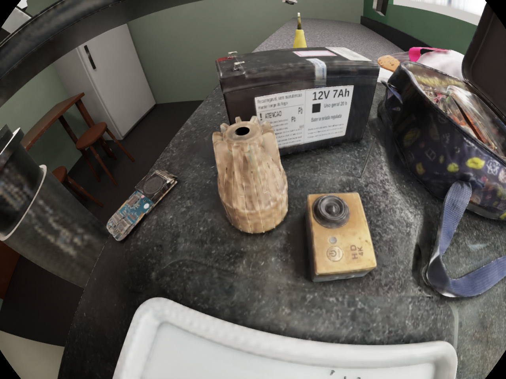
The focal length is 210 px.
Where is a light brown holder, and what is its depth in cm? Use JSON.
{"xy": [240, 184], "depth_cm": 12.4}
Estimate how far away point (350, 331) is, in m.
0.106
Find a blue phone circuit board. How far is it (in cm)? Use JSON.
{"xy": [118, 227], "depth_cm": 17.4}
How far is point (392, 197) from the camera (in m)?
0.167
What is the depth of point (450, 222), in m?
0.115
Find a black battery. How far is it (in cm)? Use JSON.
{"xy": [315, 116], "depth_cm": 18.3}
